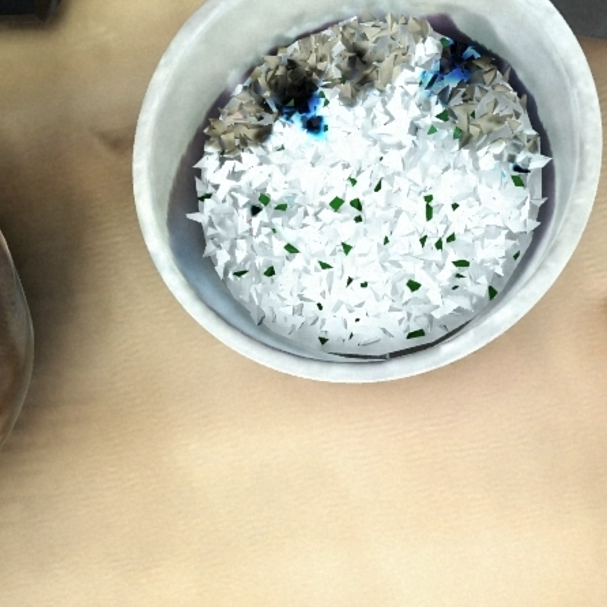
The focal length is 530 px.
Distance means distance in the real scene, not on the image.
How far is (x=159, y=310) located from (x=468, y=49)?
0.104 m

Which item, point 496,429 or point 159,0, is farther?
point 159,0

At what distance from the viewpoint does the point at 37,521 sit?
154mm

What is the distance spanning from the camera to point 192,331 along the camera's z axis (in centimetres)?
15.2

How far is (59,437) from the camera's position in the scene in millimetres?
157

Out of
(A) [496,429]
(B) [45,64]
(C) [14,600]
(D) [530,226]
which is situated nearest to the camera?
(D) [530,226]

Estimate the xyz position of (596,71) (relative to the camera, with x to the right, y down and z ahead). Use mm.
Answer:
(78, -61, 139)

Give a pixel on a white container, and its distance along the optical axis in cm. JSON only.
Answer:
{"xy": [300, 146], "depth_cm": 11.2}

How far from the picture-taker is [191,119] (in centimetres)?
11.0

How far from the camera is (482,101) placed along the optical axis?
0.105 metres

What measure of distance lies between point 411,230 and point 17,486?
136 millimetres

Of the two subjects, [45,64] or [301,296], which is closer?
[301,296]

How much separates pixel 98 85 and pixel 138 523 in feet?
0.431

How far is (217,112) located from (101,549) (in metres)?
0.121

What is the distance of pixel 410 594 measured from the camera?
13.1 centimetres

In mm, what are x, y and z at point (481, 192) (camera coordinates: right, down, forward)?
(35, -22, 103)

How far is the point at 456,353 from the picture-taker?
8.2cm

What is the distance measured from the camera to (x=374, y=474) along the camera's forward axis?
0.448 feet
